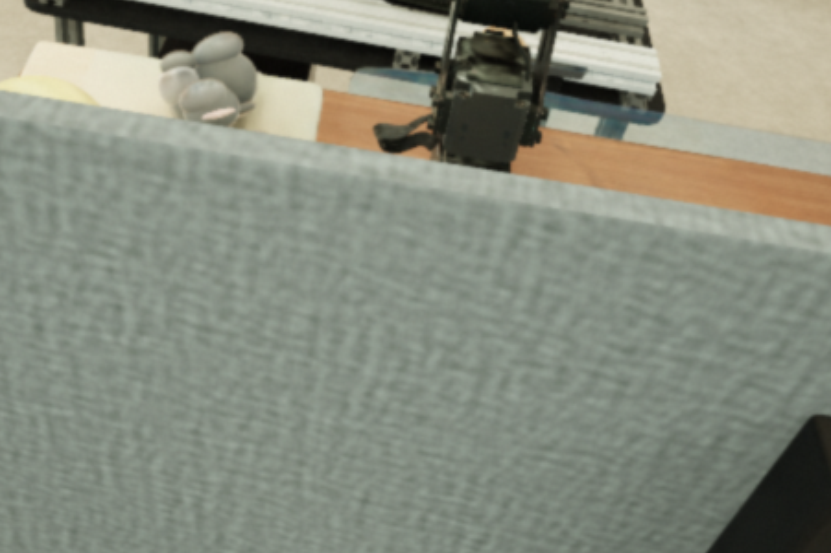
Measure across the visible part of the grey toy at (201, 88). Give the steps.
Real size ≈ 4.3 cm
Opposite edges: (168, 103), (253, 67)
Apparent size = √((253 - 168)² + (103 - 67)²) = 92 px
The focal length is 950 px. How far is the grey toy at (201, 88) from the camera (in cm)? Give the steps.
Distance from the camera = focal length × real size / apparent size = 950 × 4.3 / 92 = 44.4 cm
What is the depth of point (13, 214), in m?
0.196
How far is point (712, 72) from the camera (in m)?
1.986
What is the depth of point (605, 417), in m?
0.214
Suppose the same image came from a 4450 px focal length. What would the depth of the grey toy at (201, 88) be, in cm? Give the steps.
Distance from the camera = focal length × real size / apparent size = 4450 × 4.3 / 92 = 208.0 cm
